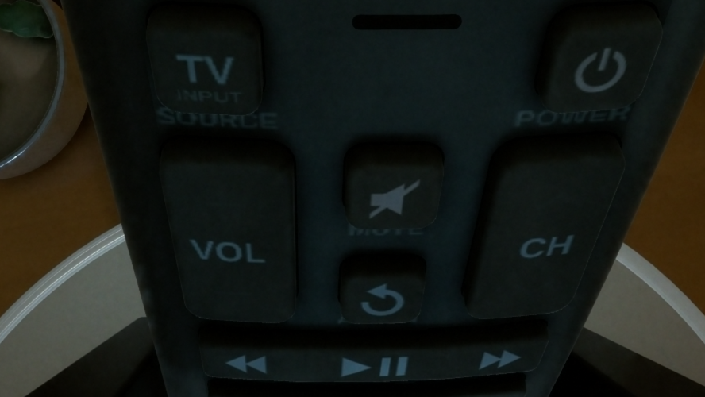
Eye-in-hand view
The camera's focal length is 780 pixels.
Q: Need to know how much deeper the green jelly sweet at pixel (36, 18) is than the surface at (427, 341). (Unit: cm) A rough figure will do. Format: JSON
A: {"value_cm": 15}
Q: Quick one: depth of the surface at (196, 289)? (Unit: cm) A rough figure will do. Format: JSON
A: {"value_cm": 7}
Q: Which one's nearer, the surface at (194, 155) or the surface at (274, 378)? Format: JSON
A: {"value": "surface at (194, 155)"}
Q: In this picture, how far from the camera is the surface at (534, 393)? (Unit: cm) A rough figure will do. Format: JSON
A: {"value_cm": 9}
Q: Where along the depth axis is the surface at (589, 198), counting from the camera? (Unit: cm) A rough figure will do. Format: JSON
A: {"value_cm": 6}
